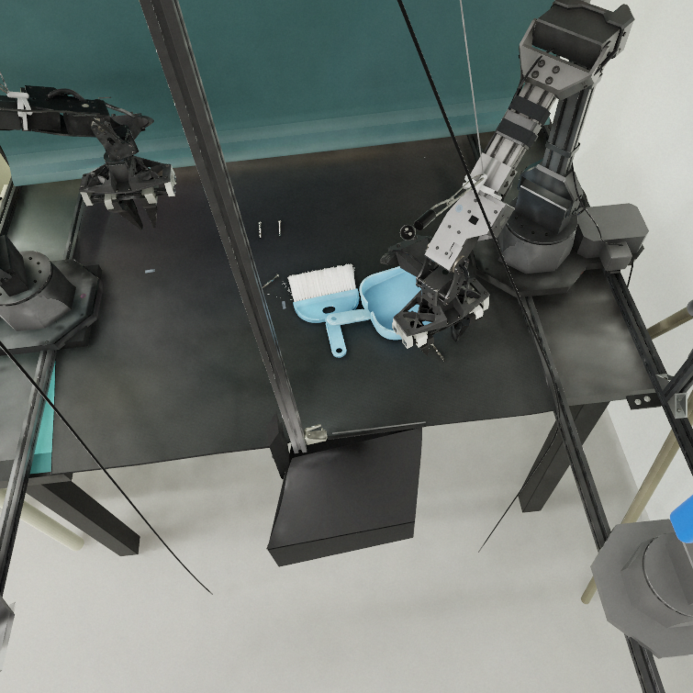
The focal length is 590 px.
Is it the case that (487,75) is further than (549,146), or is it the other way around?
(487,75)

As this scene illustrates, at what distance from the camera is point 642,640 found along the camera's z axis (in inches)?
28.66

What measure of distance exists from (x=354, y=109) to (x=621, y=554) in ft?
3.248

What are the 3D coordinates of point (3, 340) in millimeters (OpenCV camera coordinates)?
(-613, -10, 1048)

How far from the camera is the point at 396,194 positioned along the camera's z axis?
124.1cm

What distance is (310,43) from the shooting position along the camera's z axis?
1.151 meters

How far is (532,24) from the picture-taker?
0.721 m

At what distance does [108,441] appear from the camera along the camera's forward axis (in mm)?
961

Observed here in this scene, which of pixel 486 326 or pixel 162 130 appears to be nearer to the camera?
pixel 486 326

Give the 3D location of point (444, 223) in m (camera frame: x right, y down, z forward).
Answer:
(0.132, -0.165, 0.791)

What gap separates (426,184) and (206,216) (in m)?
0.471

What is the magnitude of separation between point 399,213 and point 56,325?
2.268 feet

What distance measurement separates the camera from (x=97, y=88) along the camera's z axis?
118.7 cm

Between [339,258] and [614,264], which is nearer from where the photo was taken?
[614,264]

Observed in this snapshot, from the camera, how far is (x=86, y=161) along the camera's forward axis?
129.4 cm

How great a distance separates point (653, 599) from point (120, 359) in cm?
89.2

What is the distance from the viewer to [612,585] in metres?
0.765
